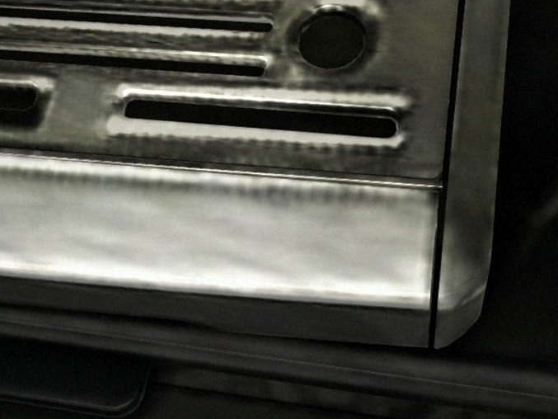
3D dist pixel column 526, row 226 to the silver espresso machine seen at column 80, row 256:
12.0 centimetres.
depth at pixel column 96, row 122:
23.3 centimetres.
nearer item, pixel column 526, row 226 vs pixel column 322, row 177:
Pixel column 322, row 177.
pixel column 489, row 332 depth:
25.2 centimetres.
Euclidean pixel column 322, row 177–pixel column 489, row 332:
6.7 centimetres.
camera range to the silver espresso machine seen at column 80, row 256:
22.2 centimetres.
deeper of pixel column 347, row 397 and pixel column 170, row 181:
Pixel column 347, row 397.
